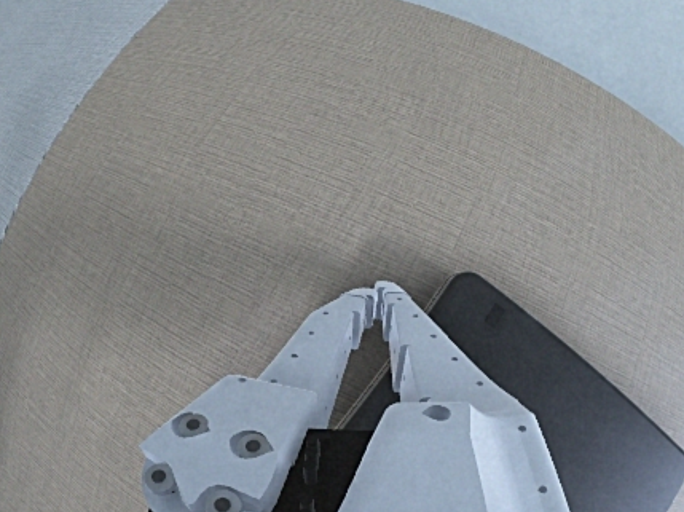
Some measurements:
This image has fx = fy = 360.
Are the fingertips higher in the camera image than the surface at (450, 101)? No.
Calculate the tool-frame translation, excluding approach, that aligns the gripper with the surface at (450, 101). Right 5.1 centimetres / up 6.0 centimetres.
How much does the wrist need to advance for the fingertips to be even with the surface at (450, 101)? 7.0 centimetres.
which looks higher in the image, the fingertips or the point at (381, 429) The fingertips.
